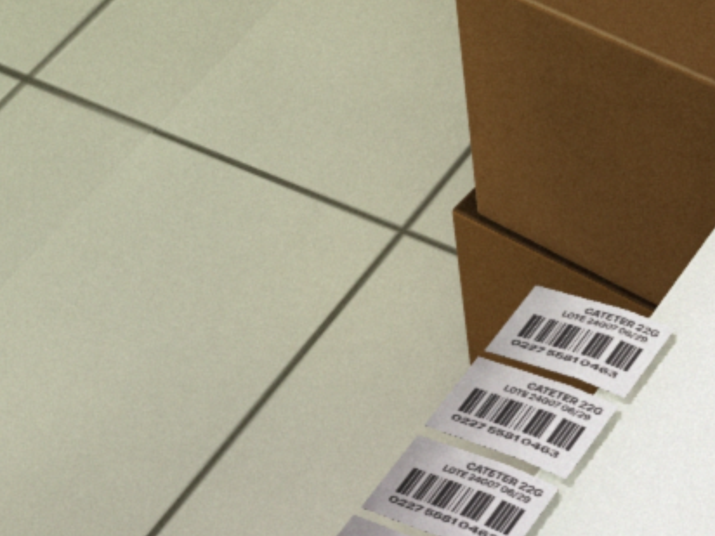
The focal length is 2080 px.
The photo places point <500, 70> at a depth of 1.46 m.
Point <299, 146> sits deeper in the scene than point <497, 372>, by 1.62 m.
Measured point to point, the barcode label at <476, 510> and point <674, 63> are 0.97 m apart.
The range from the camera to point <674, 63> is 1.33 m.
The barcode label at <476, 510> sits 0.40 m from the camera.
Of point <410, 431> and point <658, 134>, the shallower in depth is point <658, 134>.
